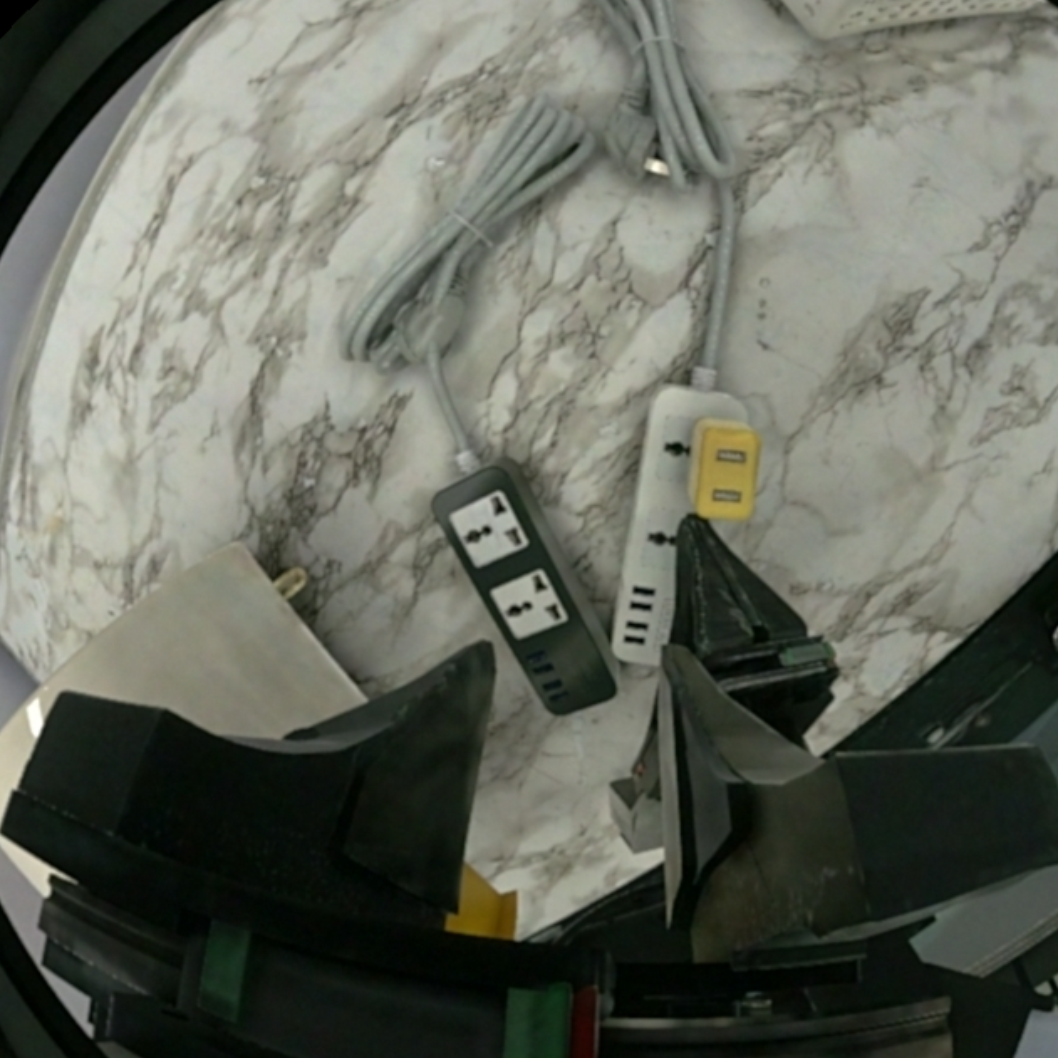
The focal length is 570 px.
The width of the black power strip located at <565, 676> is 0.056m.
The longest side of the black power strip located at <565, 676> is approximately 0.170m.
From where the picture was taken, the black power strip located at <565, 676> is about 0.344m away.
